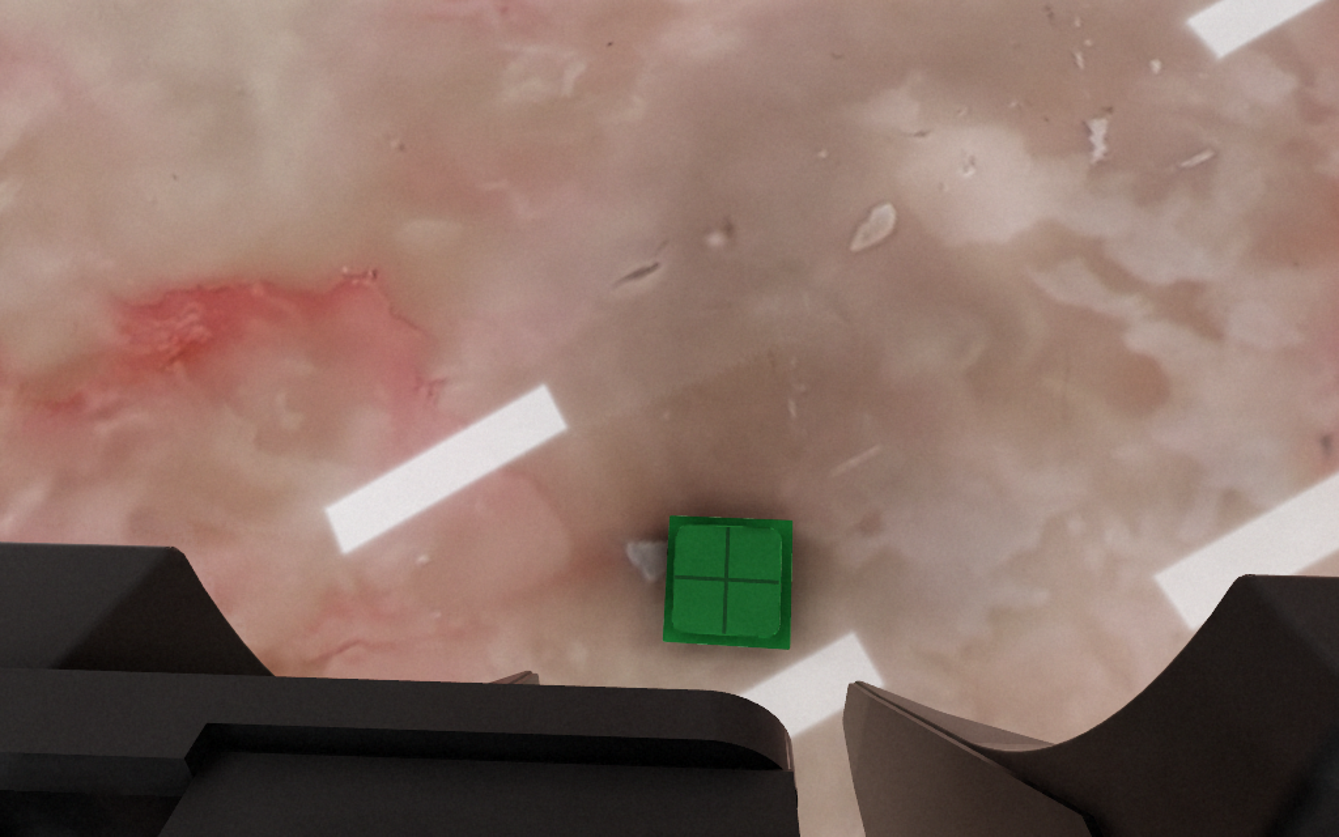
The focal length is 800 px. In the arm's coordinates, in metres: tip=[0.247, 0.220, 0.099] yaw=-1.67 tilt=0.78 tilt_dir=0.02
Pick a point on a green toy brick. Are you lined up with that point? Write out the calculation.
Green toy brick: pixel (735, 599)
Where the gripper would land if lowered straight down: (717, 672)
Gap right in the picture ≈ 0.006 m
Gap up in the picture ≈ 0.020 m
Picture right, in the arm's axes = (cos(yaw), sin(yaw)) = (cos(-1.67), sin(-1.67)) = (-0.099, -0.995)
Picture up, in the arm's axes = (-sin(yaw), cos(yaw)) = (0.995, -0.099)
Move = gap right · picture right + gap up · picture up = 0.006 · (-0.099, -0.995) + 0.020 · (0.995, -0.099) = (0.019, -0.008) m
Target = tip + move = (0.247, 0.220) + (0.019, -0.008) = (0.266, 0.212) m
Distance to move = √(0.019² + (-0.008)²) = 0.021 m
Lined up (within 0.02 m)? 0.021 ≥ 0.02, so no
